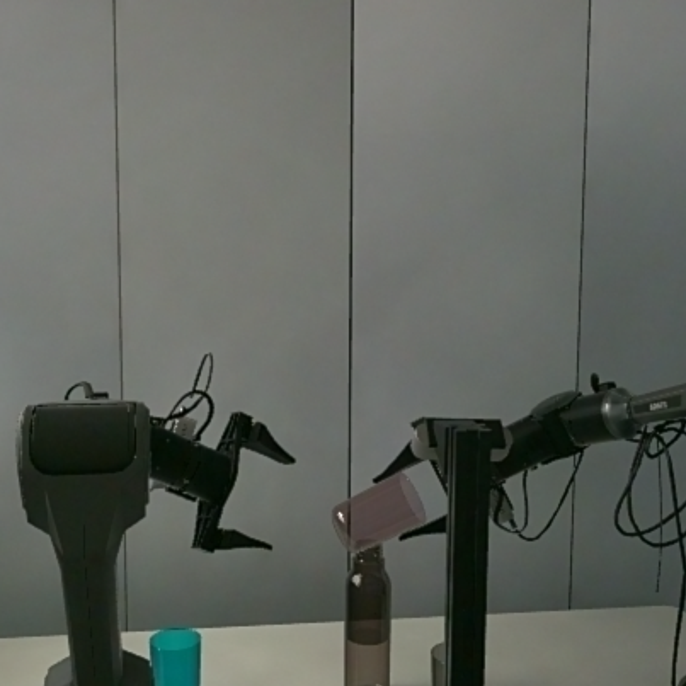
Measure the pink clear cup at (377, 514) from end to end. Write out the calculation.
True size ≈ 11.1 cm
Opposite edges: (337, 535), (418, 494)
Apparent size = √((418 - 337)² + (535 - 494)²) = 91 px
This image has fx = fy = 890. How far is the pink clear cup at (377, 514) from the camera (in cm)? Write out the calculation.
Distance = focal length · true size / apparent size = 890 · 11.1 / 91 = 108.6 cm
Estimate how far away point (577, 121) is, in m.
1.563
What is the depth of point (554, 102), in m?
1.562
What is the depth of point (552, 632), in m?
1.461
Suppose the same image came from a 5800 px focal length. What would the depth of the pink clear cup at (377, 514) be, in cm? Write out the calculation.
Distance = focal length · true size / apparent size = 5800 · 11.1 / 91 = 707.5 cm
